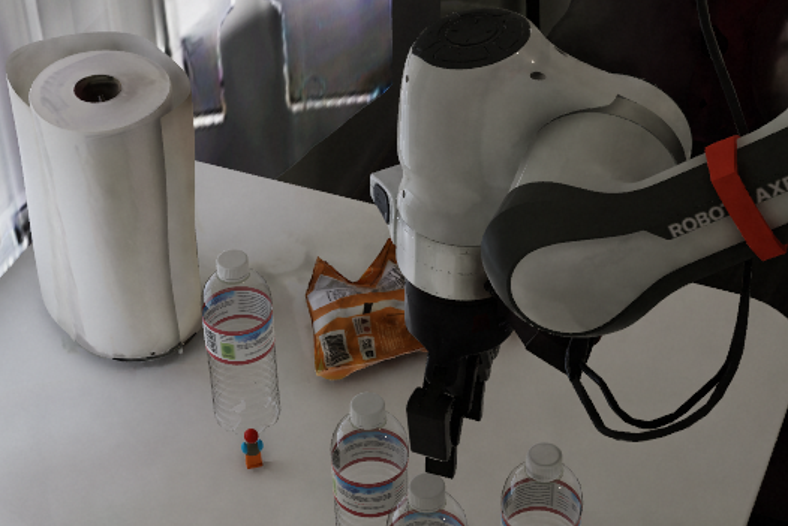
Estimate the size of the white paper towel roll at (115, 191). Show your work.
Real size ≈ 31.3 cm
Edges: (90, 33), (142, 357)
Size in pixels = sqrt((142 - 90)^2 + (357 - 33)^2) = 328 px
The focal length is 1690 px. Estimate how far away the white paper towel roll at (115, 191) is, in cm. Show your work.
Distance = focal length * real size / size in pixels = 1690 * 31.3 / 328 = 161.3 cm
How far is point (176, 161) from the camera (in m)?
1.525
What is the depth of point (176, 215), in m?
1.564
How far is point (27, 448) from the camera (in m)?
1.577
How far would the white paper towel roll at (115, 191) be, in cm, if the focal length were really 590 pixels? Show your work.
Distance = focal length * real size / size in pixels = 590 * 31.3 / 328 = 56.3 cm
